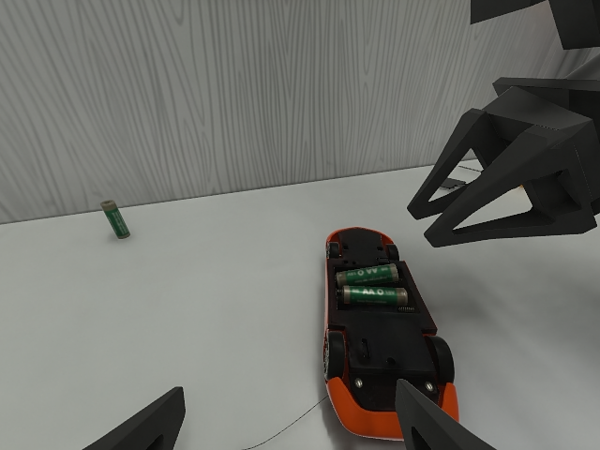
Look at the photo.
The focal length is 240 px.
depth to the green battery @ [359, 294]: 0.18 metres
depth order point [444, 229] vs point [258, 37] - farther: point [258, 37]
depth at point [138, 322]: 0.20 metres
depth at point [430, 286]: 0.23 metres
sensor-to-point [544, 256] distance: 0.26 metres
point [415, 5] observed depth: 0.37 metres
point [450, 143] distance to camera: 0.16 metres
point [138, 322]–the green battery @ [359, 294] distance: 0.19 metres
